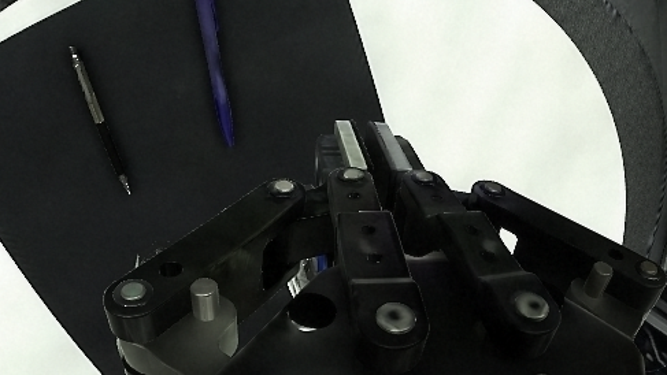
how much to nudge the hand left or right for the purple pen near (207, 18)
Give it in mm. Return JSON. Count right as positive.

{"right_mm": -81}

Estimate how far the silver black pen near (100, 123) sits to the left or right of the gripper tips. Give it in mm. Return JSON. Count right as positive.

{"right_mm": -168}

88 millimeters forward along the gripper axis — would that still leave it short of the silver black pen near (100, 123)? Return JSON.

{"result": true}

